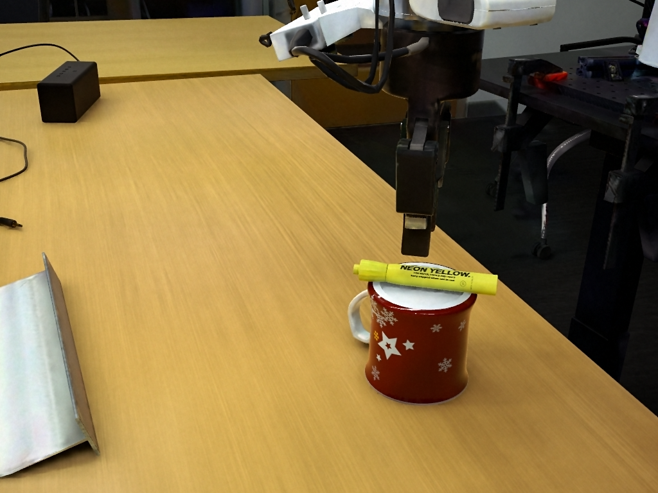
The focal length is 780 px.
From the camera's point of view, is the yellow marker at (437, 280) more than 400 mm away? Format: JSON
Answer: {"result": true}
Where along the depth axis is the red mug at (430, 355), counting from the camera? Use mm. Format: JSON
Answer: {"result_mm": 638}
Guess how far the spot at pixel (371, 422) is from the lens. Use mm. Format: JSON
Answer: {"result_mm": 635}
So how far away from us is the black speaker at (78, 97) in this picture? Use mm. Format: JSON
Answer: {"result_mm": 1400}
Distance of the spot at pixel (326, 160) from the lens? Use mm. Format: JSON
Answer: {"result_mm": 1224}
